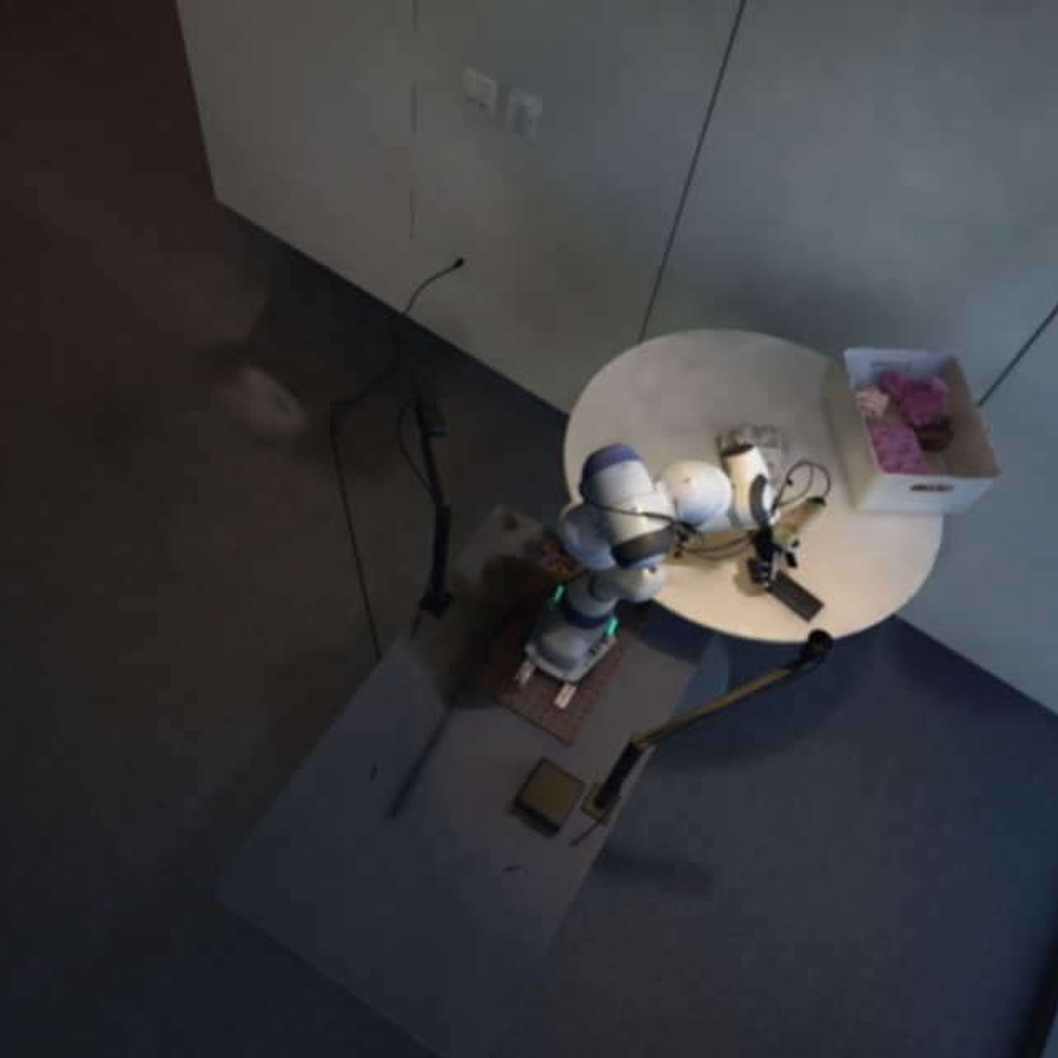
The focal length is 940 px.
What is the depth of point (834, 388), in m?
2.34
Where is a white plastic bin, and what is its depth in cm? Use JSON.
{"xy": [866, 478], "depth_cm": 216.3}
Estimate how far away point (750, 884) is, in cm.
282.8
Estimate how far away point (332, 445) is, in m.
3.56
